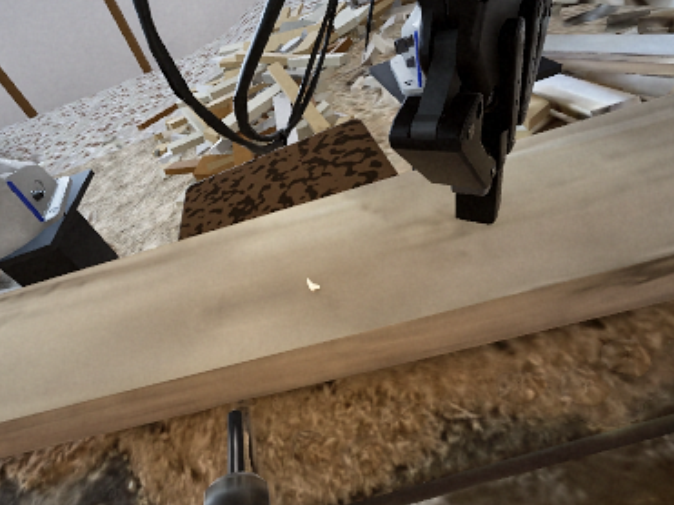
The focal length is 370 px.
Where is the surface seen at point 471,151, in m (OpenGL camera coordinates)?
(0.048, 0.037, -0.140)

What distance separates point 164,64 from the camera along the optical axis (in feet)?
0.380

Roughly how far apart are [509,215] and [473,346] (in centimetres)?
10.0

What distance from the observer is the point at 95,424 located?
0.883 feet

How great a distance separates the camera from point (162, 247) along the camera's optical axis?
355 mm

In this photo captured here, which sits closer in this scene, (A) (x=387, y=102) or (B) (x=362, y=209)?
(B) (x=362, y=209)

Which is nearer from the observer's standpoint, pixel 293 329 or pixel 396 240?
pixel 293 329

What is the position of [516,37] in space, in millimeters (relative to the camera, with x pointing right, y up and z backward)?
(64, 78, -140)

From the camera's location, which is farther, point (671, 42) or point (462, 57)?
point (671, 42)

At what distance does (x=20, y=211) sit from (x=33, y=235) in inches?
1.56

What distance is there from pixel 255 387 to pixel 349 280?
0.348ft

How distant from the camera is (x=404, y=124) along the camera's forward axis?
0.452ft

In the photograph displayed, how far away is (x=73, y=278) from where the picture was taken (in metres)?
0.351

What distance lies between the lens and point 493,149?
7.00 inches

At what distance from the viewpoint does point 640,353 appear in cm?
25.0

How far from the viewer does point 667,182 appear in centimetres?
27.8

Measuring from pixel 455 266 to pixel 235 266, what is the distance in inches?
6.93
